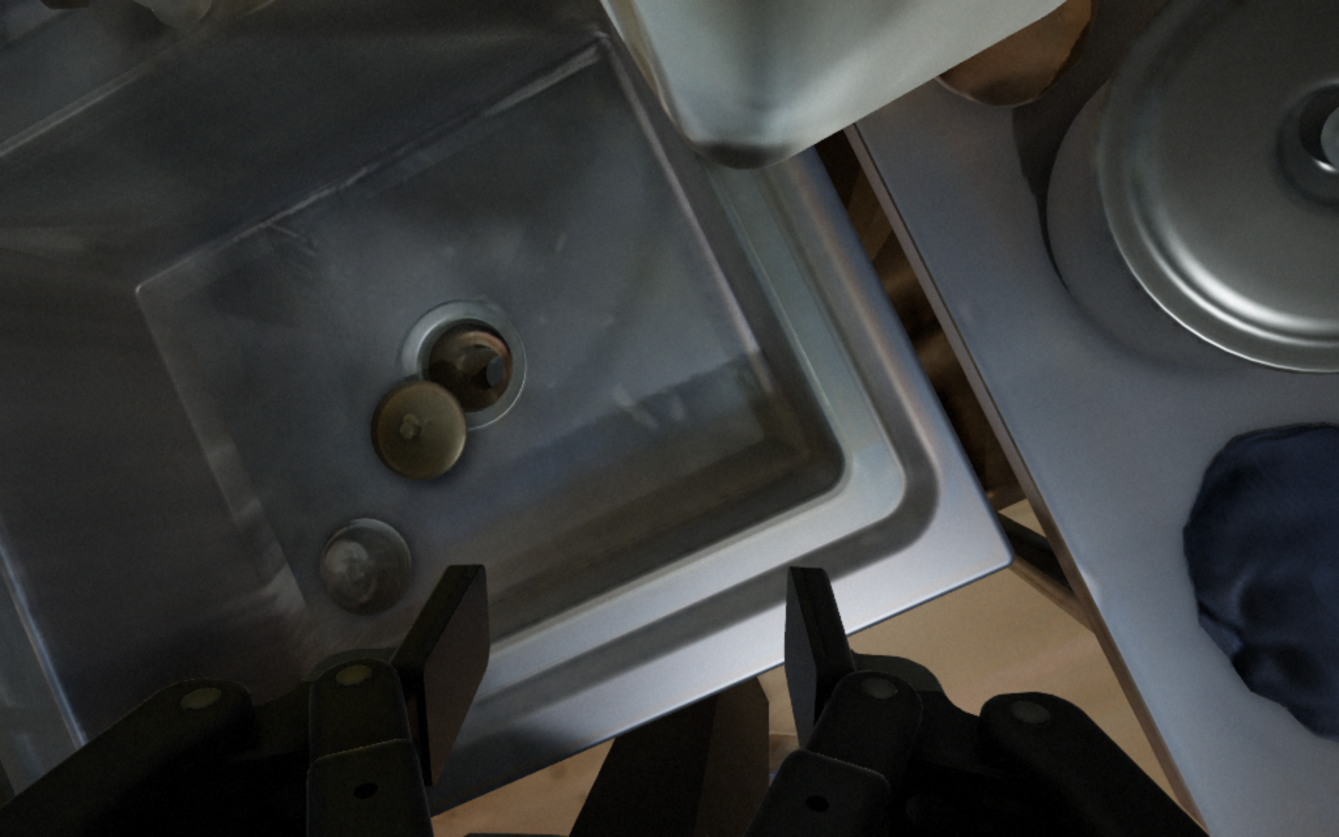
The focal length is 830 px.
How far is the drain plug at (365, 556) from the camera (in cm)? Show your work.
Physical span ~ 8.4 cm
Edges: (365, 517), (365, 615)
Span in the image = 615 - 517 = 98 px
Distance = focal length * physical span / span in the image = 830 * 8.4 / 98 = 71.1 cm
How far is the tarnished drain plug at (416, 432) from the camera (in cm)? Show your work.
Physical span ~ 8.5 cm
Edges: (384, 465), (453, 396)
Span in the image = sqrt((453 - 384)**2 + (465 - 396)**2) = 98 px
Distance = focal length * physical span / span in the image = 830 * 8.5 / 98 = 72.0 cm
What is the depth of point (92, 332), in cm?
66.9
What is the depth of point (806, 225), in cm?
45.1
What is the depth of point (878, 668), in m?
0.126
